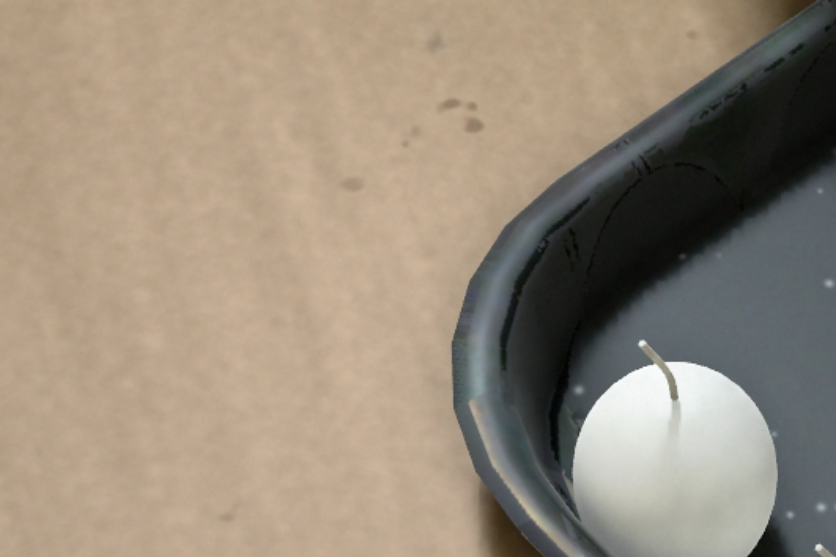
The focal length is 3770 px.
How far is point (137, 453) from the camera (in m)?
0.606
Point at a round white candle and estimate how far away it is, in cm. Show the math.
Location: (712, 494)
Endpoints: (589, 412), (761, 535)
Apparent size = sqrt((761 - 589)^2 + (535 - 412)^2) = 211 px
True size: about 3.2 cm
Depth = focal length * true size / apparent size = 3770 * 3.2 / 211 = 57.2 cm
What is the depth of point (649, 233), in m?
0.614
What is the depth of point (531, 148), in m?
0.636
